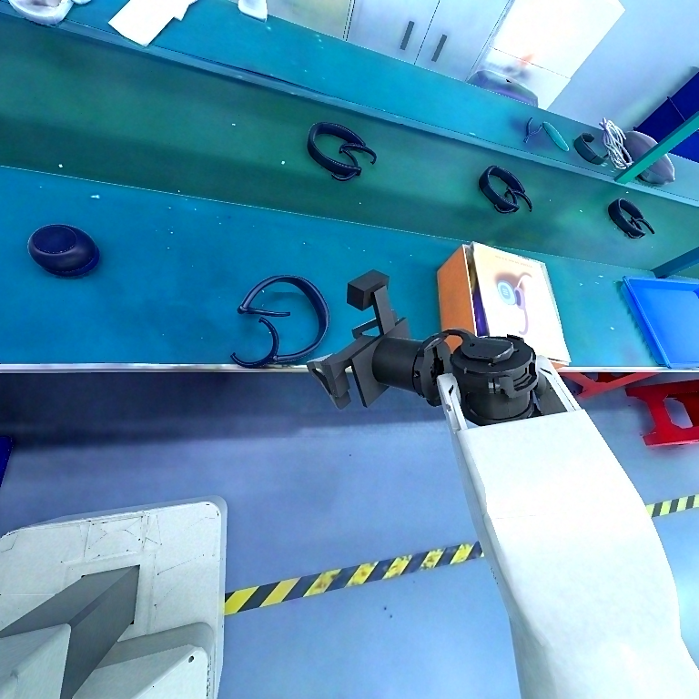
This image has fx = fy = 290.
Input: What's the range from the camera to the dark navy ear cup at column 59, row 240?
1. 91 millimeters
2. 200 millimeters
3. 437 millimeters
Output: 3
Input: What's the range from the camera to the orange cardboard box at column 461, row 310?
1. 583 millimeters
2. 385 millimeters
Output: 1
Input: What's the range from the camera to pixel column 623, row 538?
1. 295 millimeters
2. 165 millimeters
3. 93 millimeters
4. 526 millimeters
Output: 2
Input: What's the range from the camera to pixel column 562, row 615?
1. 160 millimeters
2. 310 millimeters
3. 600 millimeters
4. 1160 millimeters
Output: 1
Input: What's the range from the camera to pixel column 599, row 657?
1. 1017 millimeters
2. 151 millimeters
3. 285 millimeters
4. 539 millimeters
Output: 2
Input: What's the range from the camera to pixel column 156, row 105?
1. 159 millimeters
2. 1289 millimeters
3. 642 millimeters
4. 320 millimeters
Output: 3
